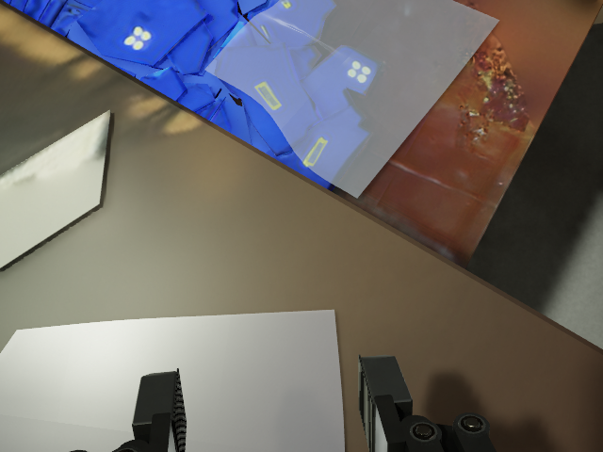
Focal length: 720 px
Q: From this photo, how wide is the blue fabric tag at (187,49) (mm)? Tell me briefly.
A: Best guess: 20 mm.
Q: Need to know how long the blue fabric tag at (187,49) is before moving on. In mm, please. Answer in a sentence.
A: I'd put the blue fabric tag at (187,49) at 31 mm.
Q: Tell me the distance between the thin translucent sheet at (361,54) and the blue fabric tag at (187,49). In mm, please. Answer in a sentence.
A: My estimate is 109 mm.
